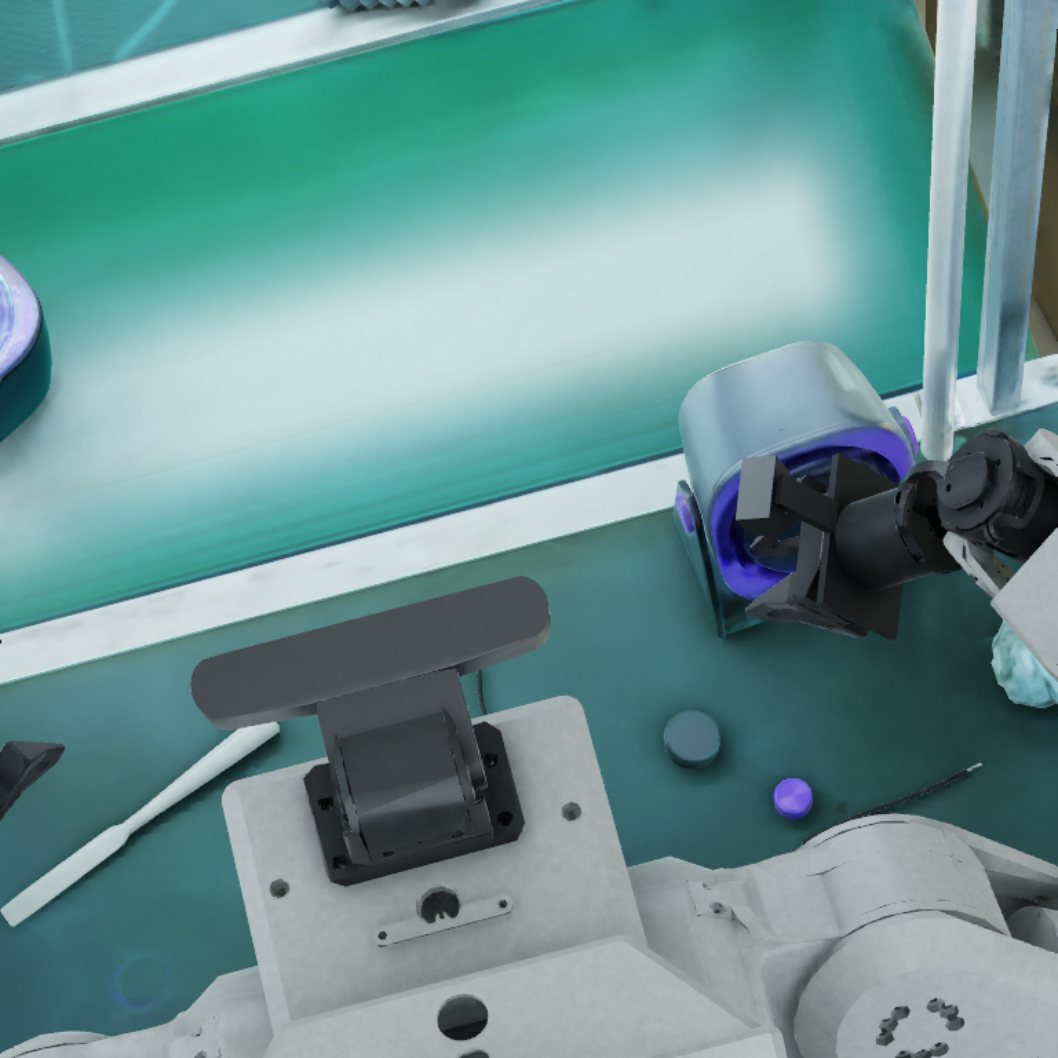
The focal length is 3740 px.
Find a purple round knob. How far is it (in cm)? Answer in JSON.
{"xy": [787, 799], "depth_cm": 256.5}
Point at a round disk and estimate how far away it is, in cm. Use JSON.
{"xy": [695, 751], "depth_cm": 258.3}
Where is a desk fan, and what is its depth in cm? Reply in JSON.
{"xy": [722, 423], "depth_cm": 250.9}
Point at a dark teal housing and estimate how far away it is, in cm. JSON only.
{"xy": [14, 400], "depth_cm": 270.9}
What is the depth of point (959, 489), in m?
2.223
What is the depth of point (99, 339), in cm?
279.0
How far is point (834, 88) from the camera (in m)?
2.825
